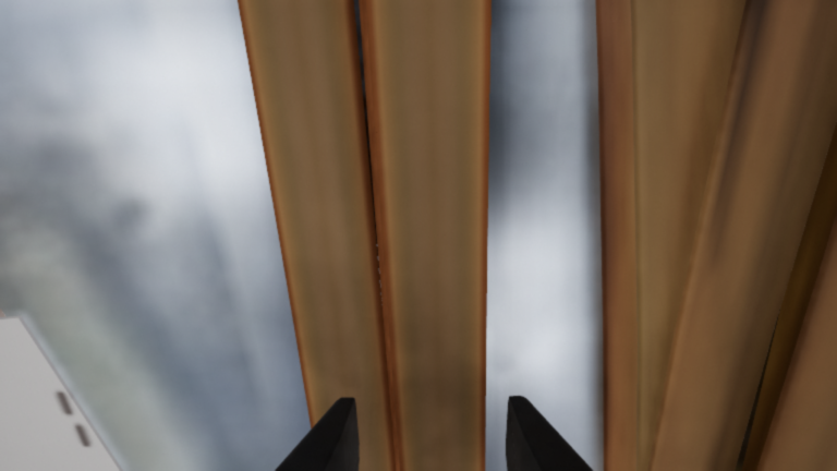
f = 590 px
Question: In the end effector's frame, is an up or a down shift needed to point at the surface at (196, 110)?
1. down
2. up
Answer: 2

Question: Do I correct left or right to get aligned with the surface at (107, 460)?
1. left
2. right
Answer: 1

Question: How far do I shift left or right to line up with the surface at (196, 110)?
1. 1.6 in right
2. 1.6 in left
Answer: 2

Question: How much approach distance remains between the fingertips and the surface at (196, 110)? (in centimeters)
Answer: 1.3 cm

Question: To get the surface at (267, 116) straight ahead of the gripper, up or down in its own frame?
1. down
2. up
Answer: 2

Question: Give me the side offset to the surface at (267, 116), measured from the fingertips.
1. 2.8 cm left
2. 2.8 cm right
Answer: 1

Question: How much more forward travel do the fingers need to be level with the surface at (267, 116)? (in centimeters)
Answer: 1.0 cm

